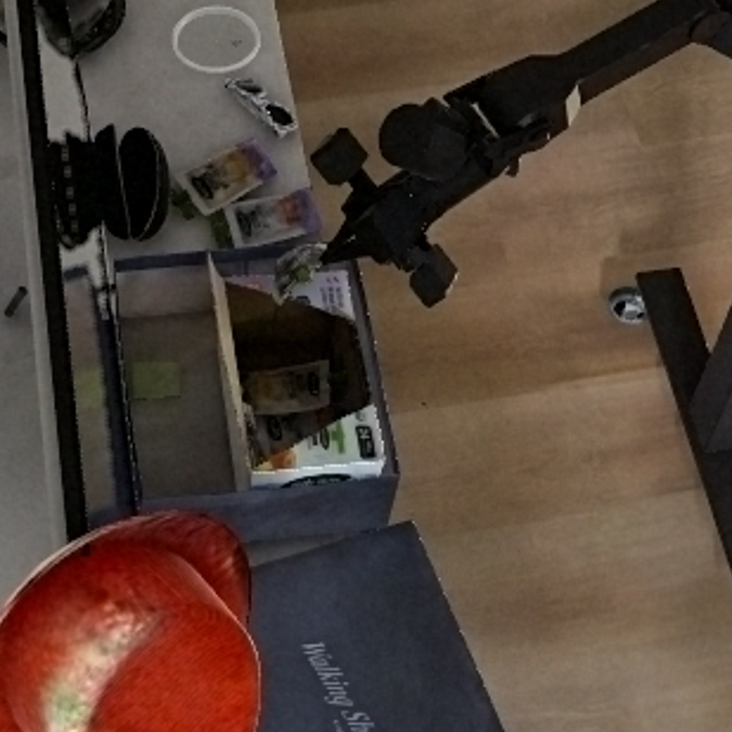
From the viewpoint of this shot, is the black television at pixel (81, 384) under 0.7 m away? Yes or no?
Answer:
No.
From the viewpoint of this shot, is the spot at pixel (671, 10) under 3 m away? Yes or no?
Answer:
Yes.
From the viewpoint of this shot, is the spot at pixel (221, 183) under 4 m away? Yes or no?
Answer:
Yes.
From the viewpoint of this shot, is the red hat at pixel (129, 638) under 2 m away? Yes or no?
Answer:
Yes.
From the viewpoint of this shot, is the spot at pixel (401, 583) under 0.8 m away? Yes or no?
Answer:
No.
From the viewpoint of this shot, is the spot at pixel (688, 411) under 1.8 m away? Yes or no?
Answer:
No.
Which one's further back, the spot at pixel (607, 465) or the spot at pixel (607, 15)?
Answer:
The spot at pixel (607, 15).
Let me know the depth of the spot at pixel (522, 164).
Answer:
2.72 m.
